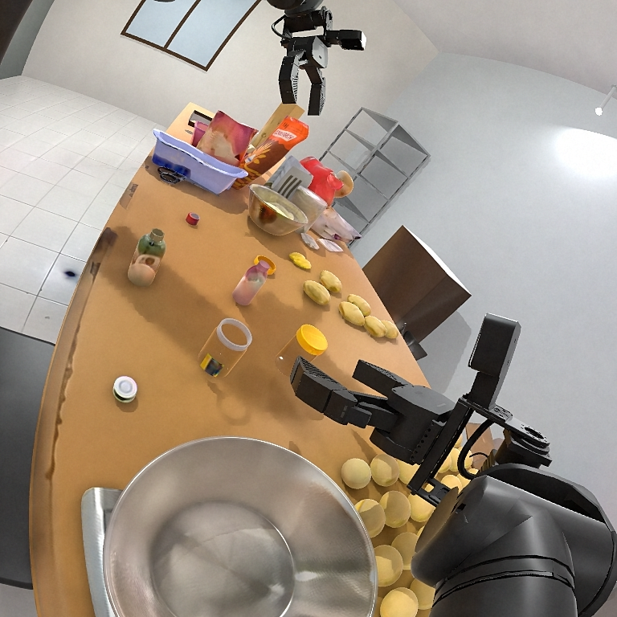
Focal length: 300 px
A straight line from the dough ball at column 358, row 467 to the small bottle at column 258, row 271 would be 29.6 cm long.
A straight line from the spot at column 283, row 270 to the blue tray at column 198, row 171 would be 32.3 cm long.
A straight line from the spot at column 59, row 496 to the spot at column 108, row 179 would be 224.8 cm long.
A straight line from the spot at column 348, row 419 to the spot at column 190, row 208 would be 52.2 cm long.
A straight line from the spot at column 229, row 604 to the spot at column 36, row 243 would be 157.1 cm long.
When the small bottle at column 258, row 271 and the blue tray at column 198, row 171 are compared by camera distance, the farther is the blue tray.
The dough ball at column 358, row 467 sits 32.3 cm from the camera.
